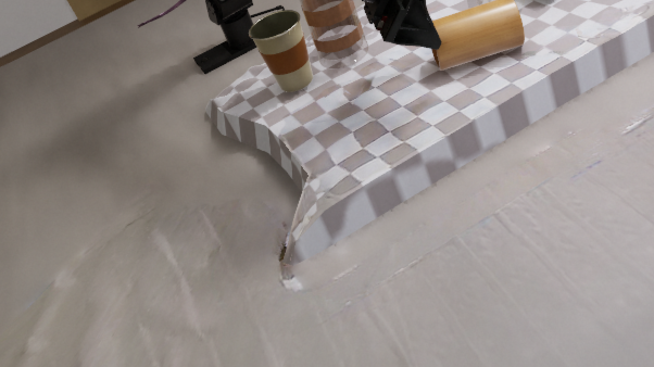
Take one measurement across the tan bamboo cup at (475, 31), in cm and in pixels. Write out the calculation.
Physical span ~ 7.1 cm
Edges: (468, 8), (483, 57)
Apparent span = sqrt((483 - 468)**2 + (57 - 8)**2) = 51 px
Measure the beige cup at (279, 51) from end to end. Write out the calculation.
Physical span ~ 12.6 cm
Edges: (271, 13), (289, 92)
Apparent span = sqrt((289 - 271)**2 + (92 - 13)**2) = 81 px
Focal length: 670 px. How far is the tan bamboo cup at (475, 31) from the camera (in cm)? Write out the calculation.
Distance = focal length * physical span / apparent span = 670 * 7.1 / 51 = 93.3 cm
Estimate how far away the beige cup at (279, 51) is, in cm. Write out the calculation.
Distance = focal length * physical span / apparent span = 670 * 12.6 / 81 = 104.2 cm
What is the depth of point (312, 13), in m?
1.014
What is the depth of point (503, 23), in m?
0.909
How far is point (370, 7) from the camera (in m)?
0.888
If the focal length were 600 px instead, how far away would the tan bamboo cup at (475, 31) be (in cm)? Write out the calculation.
Distance = focal length * physical span / apparent span = 600 * 7.1 / 51 = 83.5 cm
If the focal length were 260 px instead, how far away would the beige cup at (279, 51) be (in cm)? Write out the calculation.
Distance = focal length * physical span / apparent span = 260 * 12.6 / 81 = 40.4 cm
